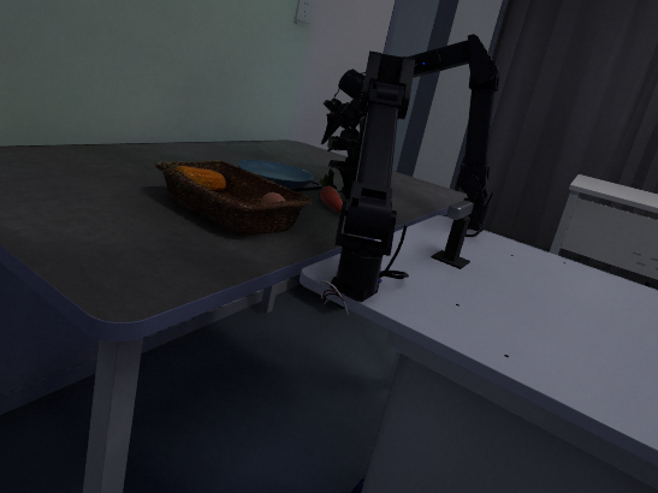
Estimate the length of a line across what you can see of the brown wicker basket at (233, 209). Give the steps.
Physical size ~ 29.7 cm
Edges: (156, 164), (293, 225)
Size in pixels = sqrt((293 - 156)**2 + (225 - 164)**2) = 150 px
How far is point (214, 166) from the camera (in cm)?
110.1
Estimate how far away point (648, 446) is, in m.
0.51
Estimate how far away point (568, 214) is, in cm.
243.5
